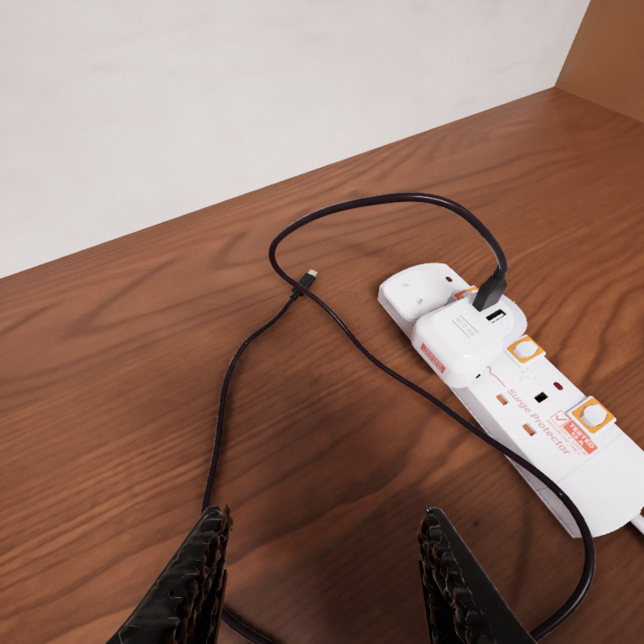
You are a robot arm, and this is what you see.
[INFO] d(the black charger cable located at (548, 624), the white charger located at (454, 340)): 14.4 centimeters
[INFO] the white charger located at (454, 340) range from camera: 20.5 centimeters
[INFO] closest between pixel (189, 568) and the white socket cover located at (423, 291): pixel (189, 568)
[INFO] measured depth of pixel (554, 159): 39.7 centimeters
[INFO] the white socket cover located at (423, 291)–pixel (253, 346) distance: 14.3 centimeters
